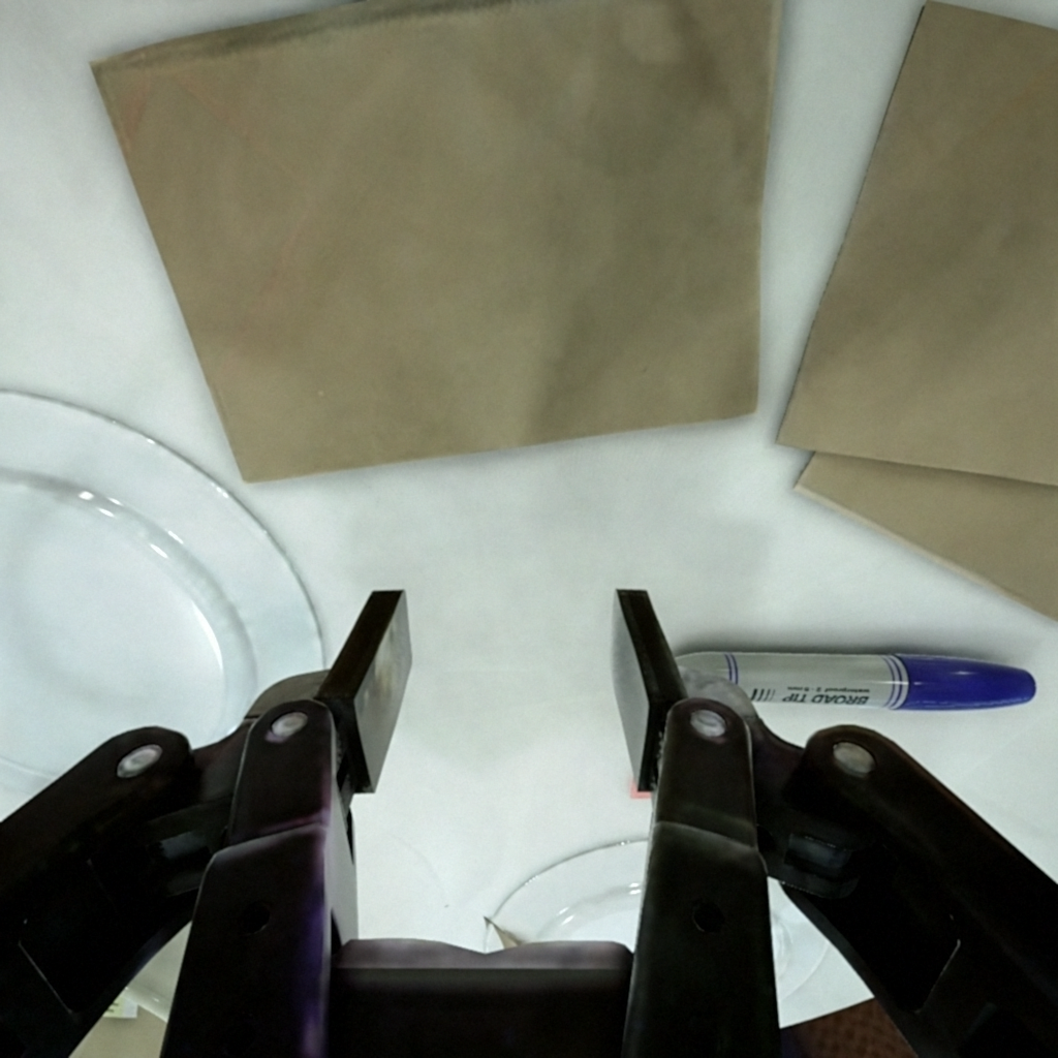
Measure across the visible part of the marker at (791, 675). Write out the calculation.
True span ~ 1.9 cm
Edge pixels: (790, 704), (792, 654)
Span in the image = sqrt((792 - 790)**2 + (704 - 654)**2) = 50 px
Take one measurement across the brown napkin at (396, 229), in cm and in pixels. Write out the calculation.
True span ~ 16.5 cm
Edge pixels: (162, 261), (764, 181)
Span in the image = sqrt((764 - 162)**2 + (261 - 181)**2) = 607 px
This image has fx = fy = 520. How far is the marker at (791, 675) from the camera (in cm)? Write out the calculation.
Depth = focal length * true span / span in the image = 520 * 1.9 / 50 = 19.8 cm
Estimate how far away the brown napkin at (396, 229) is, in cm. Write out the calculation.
Depth = focal length * true span / span in the image = 520 * 16.5 / 607 = 14.1 cm
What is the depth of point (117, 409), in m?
0.163
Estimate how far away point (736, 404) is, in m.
0.161
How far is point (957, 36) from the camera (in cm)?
12.6
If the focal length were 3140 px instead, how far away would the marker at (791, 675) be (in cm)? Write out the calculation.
Depth = focal length * true span / span in the image = 3140 * 1.9 / 50 = 119.3 cm
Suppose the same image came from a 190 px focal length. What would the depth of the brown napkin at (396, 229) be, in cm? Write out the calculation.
Depth = focal length * true span / span in the image = 190 * 16.5 / 607 = 5.2 cm
